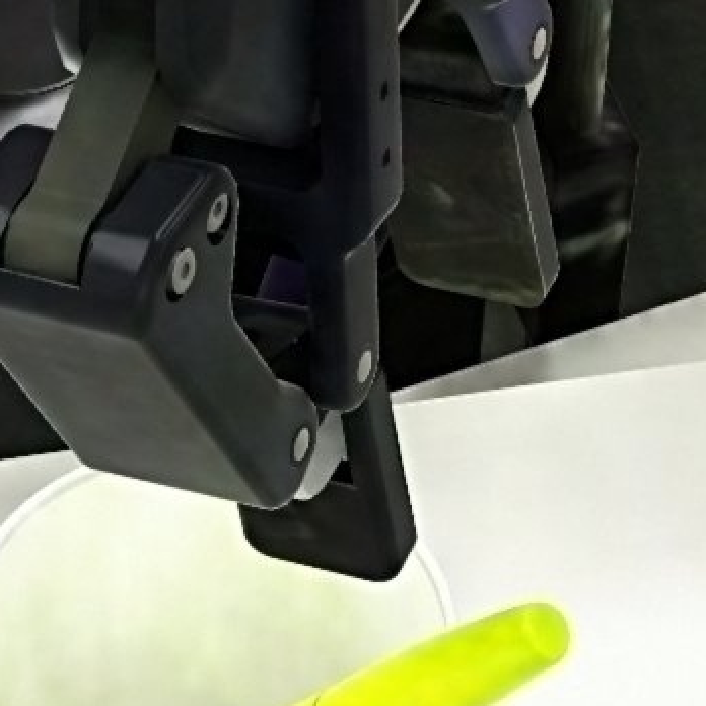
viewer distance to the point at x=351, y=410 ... 60.4 cm
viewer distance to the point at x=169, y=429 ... 56.3 cm
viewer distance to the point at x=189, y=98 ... 54.8 cm
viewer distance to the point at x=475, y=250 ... 65.3 cm
